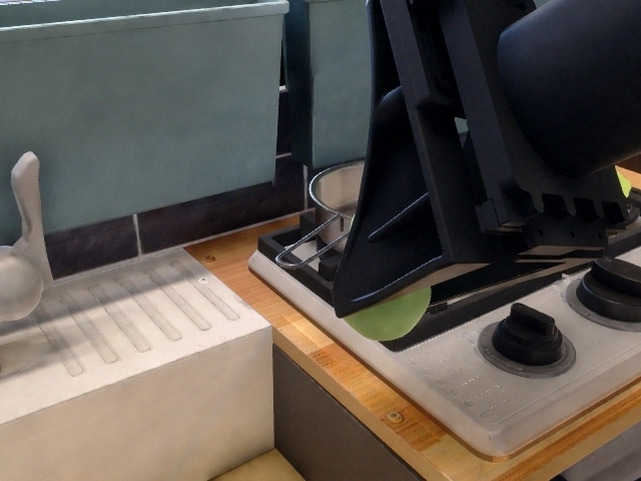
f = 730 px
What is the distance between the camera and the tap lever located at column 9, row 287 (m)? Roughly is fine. 0.35 m.
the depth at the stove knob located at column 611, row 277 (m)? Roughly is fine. 0.40 m.
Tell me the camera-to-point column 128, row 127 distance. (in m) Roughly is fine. 0.40 m.
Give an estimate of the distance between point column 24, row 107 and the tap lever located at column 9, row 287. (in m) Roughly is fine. 0.09 m.
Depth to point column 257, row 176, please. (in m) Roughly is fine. 0.47 m.
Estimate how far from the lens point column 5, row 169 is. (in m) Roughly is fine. 0.38 m.
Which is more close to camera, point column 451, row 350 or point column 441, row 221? Point column 441, row 221.
